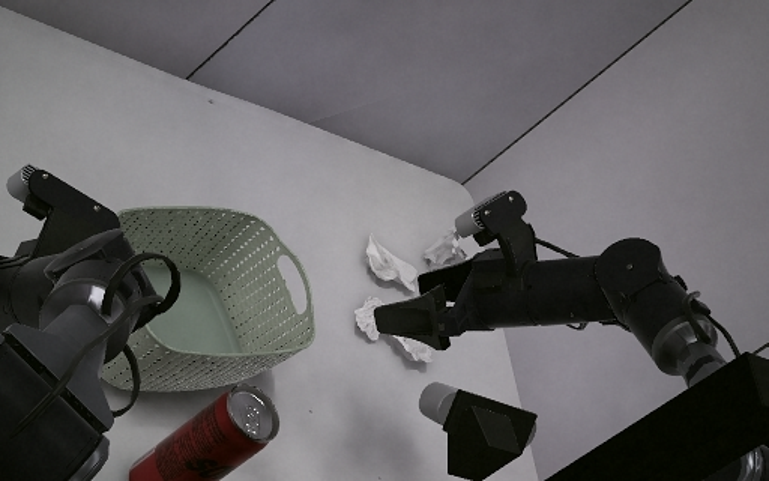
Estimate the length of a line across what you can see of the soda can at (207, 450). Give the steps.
Actual span ≈ 5.5 cm
Edge pixels: (186, 422), (226, 475)
Span in pixels = √((226 − 186)² + (475 − 422)²) = 66 px
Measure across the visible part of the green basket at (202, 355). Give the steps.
Actual span ≈ 16.4 cm
Edge pixels: (210, 206), (225, 384)
Span in pixels = √((225 − 210)² + (384 − 206)²) = 179 px
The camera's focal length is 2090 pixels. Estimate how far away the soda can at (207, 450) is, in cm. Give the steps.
Depth = focal length × actual span ÷ span in pixels = 2090 × 5.5 ÷ 66 = 174.2 cm
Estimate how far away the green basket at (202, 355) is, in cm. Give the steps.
Depth = focal length × actual span ÷ span in pixels = 2090 × 16.4 ÷ 179 = 191.5 cm
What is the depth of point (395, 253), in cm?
224.0
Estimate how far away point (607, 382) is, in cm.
215.9
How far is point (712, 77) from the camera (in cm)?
215.8
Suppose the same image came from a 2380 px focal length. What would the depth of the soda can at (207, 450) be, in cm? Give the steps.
Depth = focal length × actual span ÷ span in pixels = 2380 × 5.5 ÷ 66 = 198.3 cm
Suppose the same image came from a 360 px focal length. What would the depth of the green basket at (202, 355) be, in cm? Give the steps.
Depth = focal length × actual span ÷ span in pixels = 360 × 16.4 ÷ 179 = 33.0 cm
